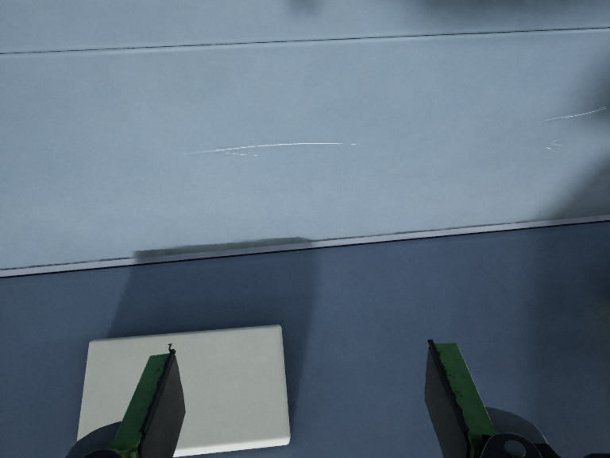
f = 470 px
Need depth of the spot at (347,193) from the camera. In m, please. 0.517 metres
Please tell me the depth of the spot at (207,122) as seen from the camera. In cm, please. 39.4 centimetres
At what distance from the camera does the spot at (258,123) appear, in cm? 40.3 centimetres
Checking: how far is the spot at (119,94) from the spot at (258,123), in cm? 11.2 centimetres
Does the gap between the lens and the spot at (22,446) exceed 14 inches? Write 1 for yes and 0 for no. 1
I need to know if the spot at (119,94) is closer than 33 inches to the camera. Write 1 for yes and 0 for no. 1
